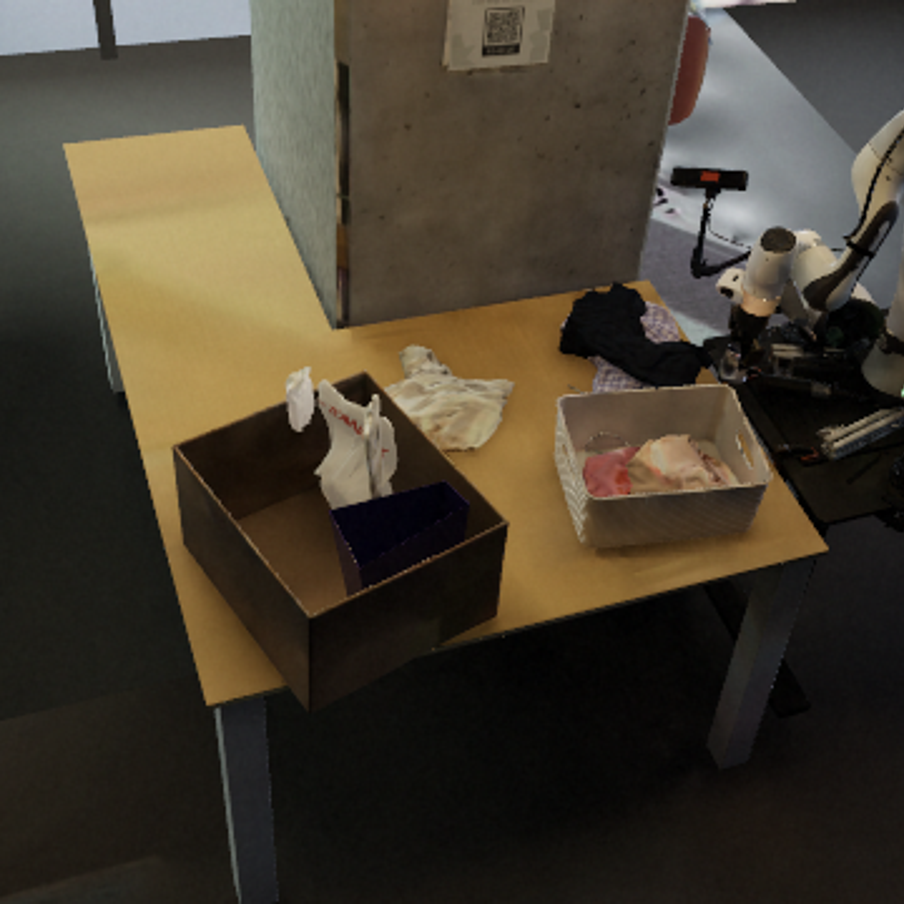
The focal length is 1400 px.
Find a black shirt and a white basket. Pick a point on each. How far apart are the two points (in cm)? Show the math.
Black shirt: pixel (618, 315), depth ~ 314.1 cm
White basket: pixel (699, 415), depth ~ 296.0 cm
Offset in the image plane ~ 28.5 cm
Depth offset = 314.1 - 296.0 = 18.1 cm
Total distance = sqrt(offset in the image plane**2 + depth offset**2) = sqrt(28.5**2 + 18.1**2) = 33.8 cm
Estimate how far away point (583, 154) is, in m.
3.069
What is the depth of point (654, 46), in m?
2.942
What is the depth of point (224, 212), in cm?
339.1
